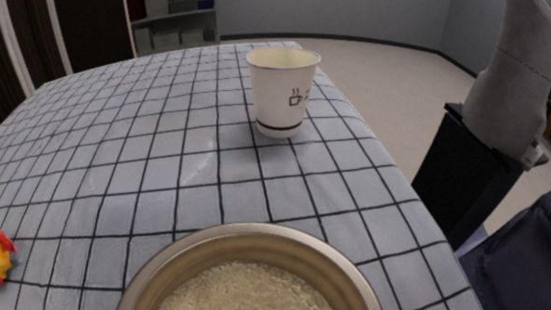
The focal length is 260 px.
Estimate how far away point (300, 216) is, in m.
0.201
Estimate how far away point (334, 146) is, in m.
0.266
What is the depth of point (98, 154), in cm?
25.8
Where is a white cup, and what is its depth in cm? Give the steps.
Position in the image: (281, 115)
Edge pixels: (250, 82), (308, 99)
Apparent size = sqrt((308 - 250)^2 + (99 - 82)^2) = 60 px
Real size ≈ 6.1 cm
Depth = focal length * real size / apparent size = 260 * 6.1 / 60 = 26.4 cm
